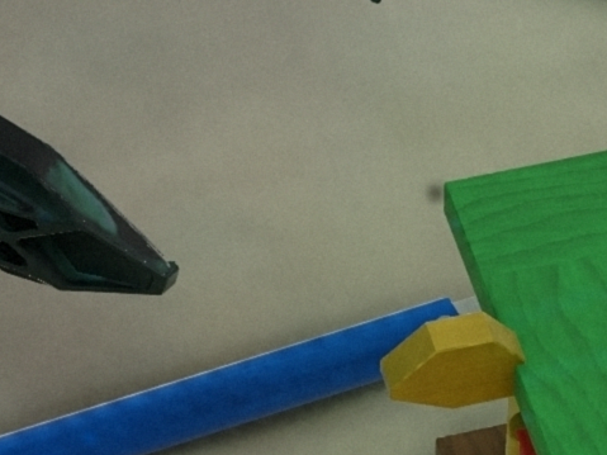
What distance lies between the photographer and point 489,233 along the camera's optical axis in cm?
49.9

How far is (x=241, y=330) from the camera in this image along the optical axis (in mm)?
591

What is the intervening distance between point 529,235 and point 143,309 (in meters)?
0.12

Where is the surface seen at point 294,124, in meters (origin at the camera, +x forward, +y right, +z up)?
(0.632, -0.002, 0.023)

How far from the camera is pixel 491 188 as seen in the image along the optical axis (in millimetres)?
507

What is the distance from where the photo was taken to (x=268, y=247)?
0.61 m

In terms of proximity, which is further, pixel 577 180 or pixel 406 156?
pixel 406 156

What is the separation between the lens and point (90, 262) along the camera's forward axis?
48.5 cm

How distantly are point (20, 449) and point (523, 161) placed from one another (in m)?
0.14

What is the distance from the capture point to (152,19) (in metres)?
0.66

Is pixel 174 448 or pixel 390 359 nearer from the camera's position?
pixel 390 359

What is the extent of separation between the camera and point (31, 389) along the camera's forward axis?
0.58 metres

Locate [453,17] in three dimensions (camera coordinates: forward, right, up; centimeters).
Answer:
(65.5, 3.5, 4.9)

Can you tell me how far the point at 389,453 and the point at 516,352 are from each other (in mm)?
96

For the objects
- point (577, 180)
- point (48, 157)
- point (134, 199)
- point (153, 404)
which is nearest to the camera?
point (48, 157)

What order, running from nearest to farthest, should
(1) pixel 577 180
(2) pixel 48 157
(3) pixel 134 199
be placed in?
1. (2) pixel 48 157
2. (1) pixel 577 180
3. (3) pixel 134 199

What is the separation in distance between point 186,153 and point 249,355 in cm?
6.1

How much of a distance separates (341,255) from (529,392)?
5.34 inches

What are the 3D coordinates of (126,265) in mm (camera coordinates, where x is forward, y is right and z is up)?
(482, -30, -7)

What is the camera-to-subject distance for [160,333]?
0.59 meters

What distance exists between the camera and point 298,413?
57.6cm

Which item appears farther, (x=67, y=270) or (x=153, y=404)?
(x=153, y=404)
